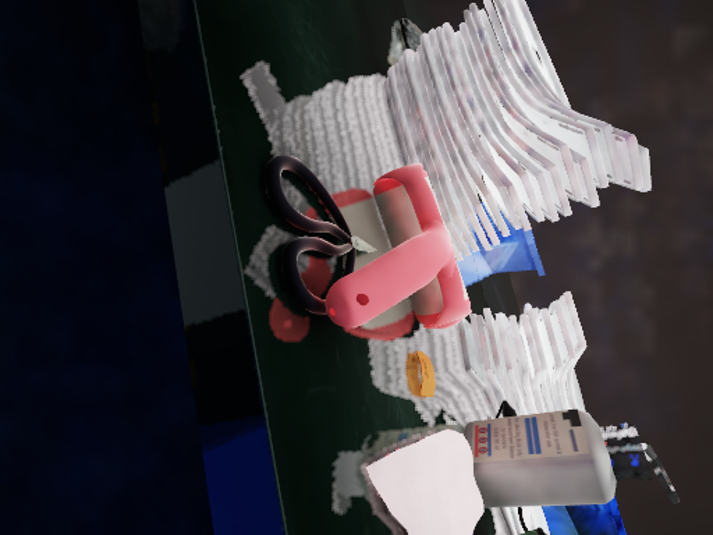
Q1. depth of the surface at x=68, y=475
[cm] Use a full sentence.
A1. The surface at x=68, y=475 lies at roughly 74.2 cm from the camera.

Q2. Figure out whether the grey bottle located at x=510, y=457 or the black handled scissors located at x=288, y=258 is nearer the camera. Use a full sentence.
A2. Depth-wise, of the black handled scissors located at x=288, y=258 and the grey bottle located at x=510, y=457, the nearer is the black handled scissors.

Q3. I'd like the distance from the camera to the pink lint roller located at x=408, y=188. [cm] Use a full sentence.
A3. The pink lint roller located at x=408, y=188 sits 28.5 cm from the camera.

